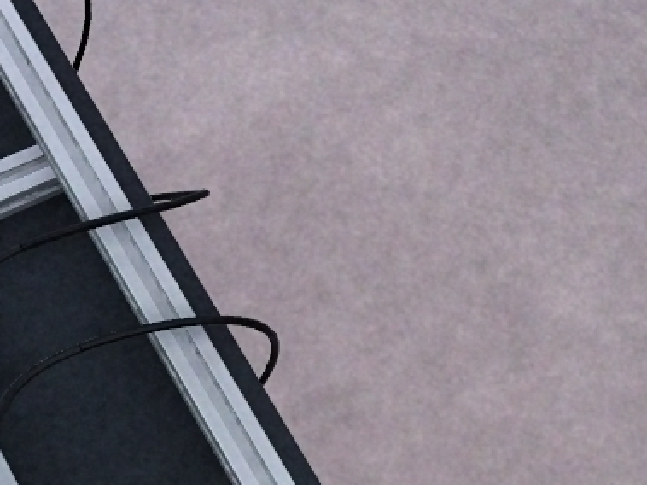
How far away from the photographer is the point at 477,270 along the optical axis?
1.300 m

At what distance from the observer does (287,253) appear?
1263 mm

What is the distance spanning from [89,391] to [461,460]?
2.587ft

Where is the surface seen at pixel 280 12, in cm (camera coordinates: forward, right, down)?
(140.4, -5.7, -30.9)

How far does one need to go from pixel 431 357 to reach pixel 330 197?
0.239 metres

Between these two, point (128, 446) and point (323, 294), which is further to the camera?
point (323, 294)

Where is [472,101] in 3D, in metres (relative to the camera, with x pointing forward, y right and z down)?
(1.402, 0.201, -0.191)

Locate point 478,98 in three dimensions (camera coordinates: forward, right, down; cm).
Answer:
(140.6, 21.1, -19.6)

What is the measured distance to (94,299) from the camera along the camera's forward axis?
498 millimetres

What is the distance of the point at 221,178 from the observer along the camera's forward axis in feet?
4.227

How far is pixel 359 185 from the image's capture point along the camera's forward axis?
1.319 meters

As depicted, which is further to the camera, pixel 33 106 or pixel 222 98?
pixel 222 98

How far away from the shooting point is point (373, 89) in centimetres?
138.1

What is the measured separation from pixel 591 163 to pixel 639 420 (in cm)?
35.6

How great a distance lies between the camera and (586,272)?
1327 millimetres

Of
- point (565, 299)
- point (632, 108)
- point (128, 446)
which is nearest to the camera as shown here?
point (128, 446)

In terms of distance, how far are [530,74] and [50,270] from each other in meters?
1.056

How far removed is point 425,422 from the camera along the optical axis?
120.8 cm

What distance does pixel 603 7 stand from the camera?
1.509 m

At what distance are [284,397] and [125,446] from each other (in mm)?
724

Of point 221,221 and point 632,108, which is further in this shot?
point 632,108

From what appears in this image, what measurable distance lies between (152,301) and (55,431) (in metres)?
0.075

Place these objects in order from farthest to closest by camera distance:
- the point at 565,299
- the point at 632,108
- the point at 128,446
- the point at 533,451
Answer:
the point at 632,108 → the point at 565,299 → the point at 533,451 → the point at 128,446
